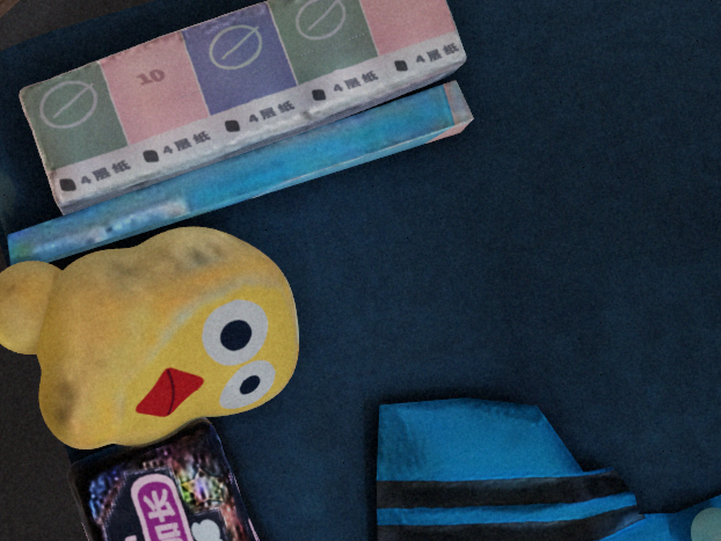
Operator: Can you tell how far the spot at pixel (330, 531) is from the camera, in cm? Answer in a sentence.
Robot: From the viewpoint of this photo, the spot at pixel (330, 531) is 106.4 cm away.
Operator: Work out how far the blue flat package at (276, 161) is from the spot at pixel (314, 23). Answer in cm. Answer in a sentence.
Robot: The estimated distance from the spot at pixel (314, 23) to the blue flat package at (276, 161) is 8.7 cm.
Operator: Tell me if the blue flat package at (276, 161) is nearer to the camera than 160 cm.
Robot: yes
